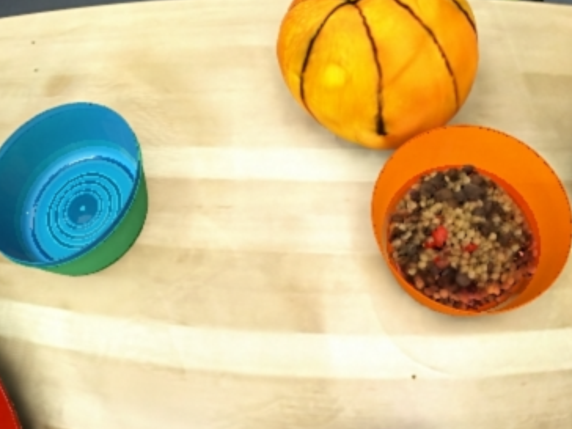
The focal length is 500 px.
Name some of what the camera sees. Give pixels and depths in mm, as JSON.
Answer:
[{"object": "green bowl", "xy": [85, 263], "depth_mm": 287}, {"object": "orange plastic bowl", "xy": [520, 181], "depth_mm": 294}, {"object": "orange pumpkin", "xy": [363, 71], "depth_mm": 271}, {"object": "blue bowl", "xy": [58, 170], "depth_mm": 348}]

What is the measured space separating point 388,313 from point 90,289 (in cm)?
19.4

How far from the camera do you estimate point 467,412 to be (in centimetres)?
25.9

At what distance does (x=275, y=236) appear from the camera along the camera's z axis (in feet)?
1.05

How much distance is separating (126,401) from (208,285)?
0.297ft

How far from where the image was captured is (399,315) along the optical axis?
29.0 centimetres

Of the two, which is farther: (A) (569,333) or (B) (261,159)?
(B) (261,159)

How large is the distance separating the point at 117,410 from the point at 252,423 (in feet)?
0.27

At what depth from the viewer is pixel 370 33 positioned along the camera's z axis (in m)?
0.26

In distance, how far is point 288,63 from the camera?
0.30 m

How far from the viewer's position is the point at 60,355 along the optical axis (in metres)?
0.29

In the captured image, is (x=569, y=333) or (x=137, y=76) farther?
(x=137, y=76)

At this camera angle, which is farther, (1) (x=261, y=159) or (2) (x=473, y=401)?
(1) (x=261, y=159)

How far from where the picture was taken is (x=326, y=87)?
0.937ft

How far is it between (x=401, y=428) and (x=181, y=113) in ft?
0.89

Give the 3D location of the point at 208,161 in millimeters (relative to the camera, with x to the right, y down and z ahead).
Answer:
(-56, -38, 352)

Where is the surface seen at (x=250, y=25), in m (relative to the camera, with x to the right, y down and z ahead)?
(-0.032, -0.165, 0.412)

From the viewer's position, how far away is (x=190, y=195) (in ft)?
1.12
